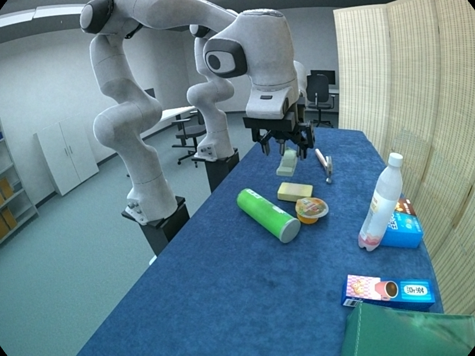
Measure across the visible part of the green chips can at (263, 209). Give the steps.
Actual size ≈ 6.4 cm
Edge pixels: (256, 220), (269, 202)
Size in pixels = √((269 - 256)² + (220 - 202)²) = 22 px
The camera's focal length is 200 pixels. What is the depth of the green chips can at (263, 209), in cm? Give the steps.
Depth = focal length × actual size / size in pixels = 200 × 6.4 / 22 = 58.2 cm
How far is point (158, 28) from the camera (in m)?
0.352
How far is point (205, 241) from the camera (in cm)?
53.7
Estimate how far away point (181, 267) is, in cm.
46.0
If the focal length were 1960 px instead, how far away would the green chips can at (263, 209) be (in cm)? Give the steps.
Depth = focal length × actual size / size in pixels = 1960 × 6.4 / 22 = 570.2 cm
